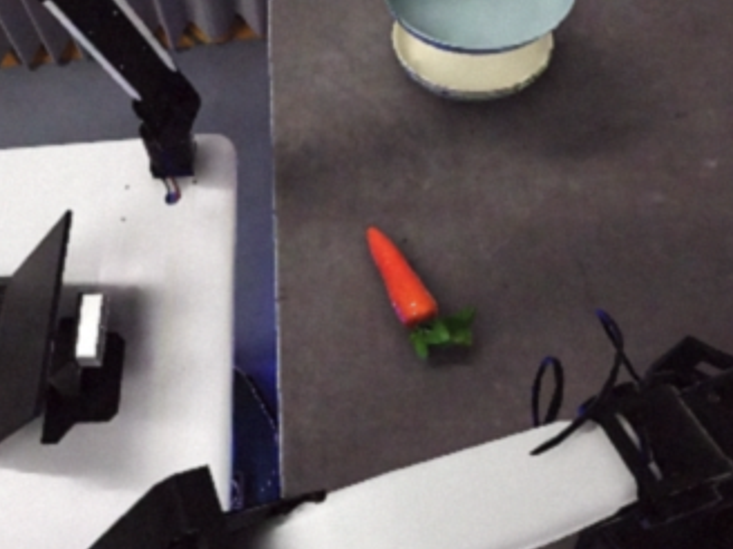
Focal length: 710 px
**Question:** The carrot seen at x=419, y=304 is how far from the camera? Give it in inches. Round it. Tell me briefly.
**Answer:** About 30 in.

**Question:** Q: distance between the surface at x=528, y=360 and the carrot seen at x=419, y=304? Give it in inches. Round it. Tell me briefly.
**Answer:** Close to 5 in.

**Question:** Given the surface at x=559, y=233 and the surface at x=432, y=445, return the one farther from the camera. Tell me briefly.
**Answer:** The surface at x=559, y=233 is more distant.

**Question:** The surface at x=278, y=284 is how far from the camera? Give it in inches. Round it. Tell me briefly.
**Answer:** 32 in or so.

